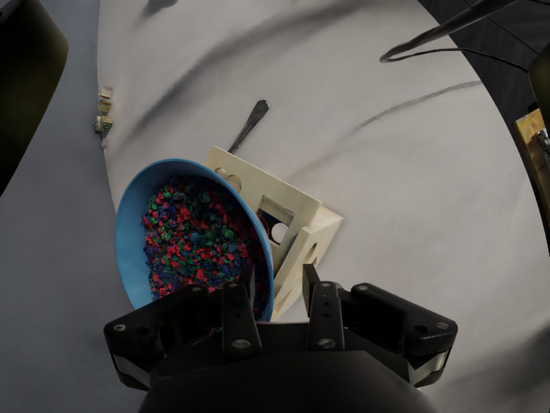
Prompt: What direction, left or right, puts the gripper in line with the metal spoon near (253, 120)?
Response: Left, as far as I can tell.

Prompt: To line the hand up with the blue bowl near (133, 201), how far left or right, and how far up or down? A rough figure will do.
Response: 5 inches left and 2 inches up in the gripper's frame.

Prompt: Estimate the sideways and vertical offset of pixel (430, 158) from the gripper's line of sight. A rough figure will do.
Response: Move 8 inches right and 4 inches up to align with pixel (430, 158).

